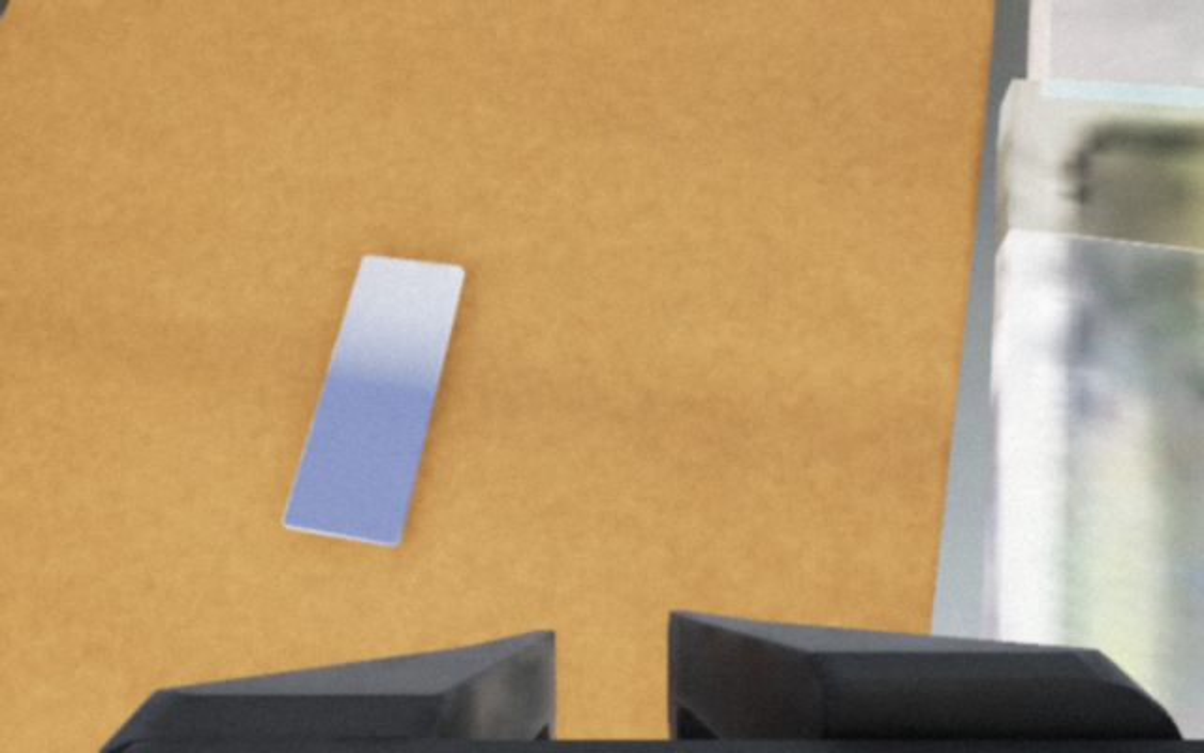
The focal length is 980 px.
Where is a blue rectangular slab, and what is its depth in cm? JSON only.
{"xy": [399, 339], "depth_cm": 19.7}
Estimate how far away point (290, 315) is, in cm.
20.4
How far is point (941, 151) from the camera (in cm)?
20.2
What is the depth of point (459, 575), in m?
0.181
